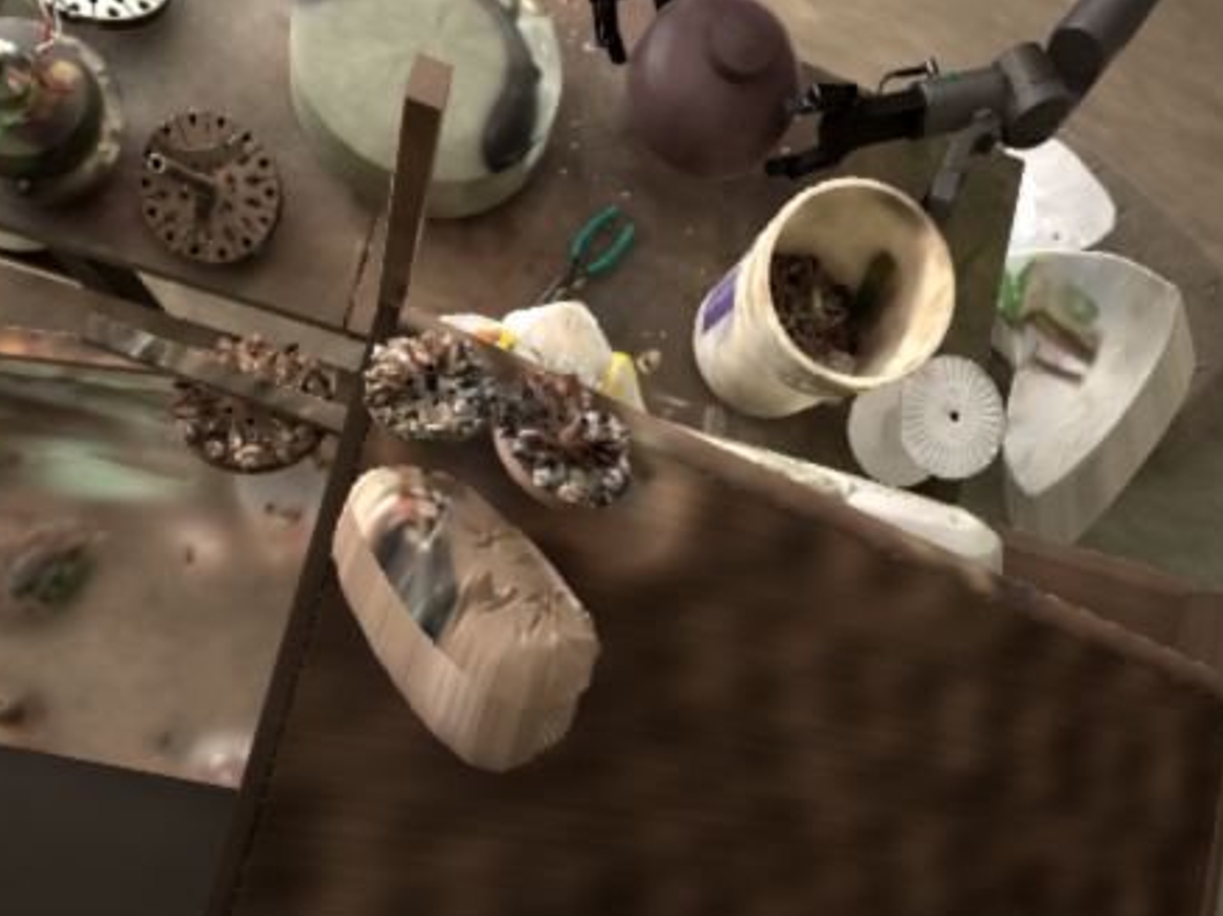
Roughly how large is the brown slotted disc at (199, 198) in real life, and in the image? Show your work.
Physical size: about 13.4 cm
Endpoints: (161, 237), (259, 140)
Size in pixels = sqrt((259 - 161)^2 + (237 - 140)^2) = 138 px
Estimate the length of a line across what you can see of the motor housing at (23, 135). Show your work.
Physical size: about 15.0 cm
Endpoints: (23, 20), (23, 200)
Size in pixels = 200 - 20 = 180 px
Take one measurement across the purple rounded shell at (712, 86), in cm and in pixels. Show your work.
Physical size: about 17.9 cm
Endpoints: (626, 86), (800, 86)
Size in pixels = 800 - 626 = 174 px
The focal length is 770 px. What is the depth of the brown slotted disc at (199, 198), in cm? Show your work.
Depth = focal length * physical size / size in pixels = 770 * 13.4 / 138 = 74.8 cm
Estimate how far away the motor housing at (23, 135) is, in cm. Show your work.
Depth = focal length * physical size / size in pixels = 770 * 15.0 / 180 = 64.2 cm
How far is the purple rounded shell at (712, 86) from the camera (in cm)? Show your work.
Depth = focal length * physical size / size in pixels = 770 * 17.9 / 174 = 79.2 cm
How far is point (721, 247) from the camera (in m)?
0.901
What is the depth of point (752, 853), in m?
0.688
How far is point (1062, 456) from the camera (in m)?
1.464
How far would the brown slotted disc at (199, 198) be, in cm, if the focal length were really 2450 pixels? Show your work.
Depth = focal length * physical size / size in pixels = 2450 * 13.4 / 138 = 237.9 cm
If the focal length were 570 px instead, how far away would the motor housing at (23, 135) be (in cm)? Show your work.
Depth = focal length * physical size / size in pixels = 570 * 15.0 / 180 = 47.5 cm
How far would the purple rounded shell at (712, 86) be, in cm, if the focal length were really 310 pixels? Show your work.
Depth = focal length * physical size / size in pixels = 310 * 17.9 / 174 = 31.9 cm
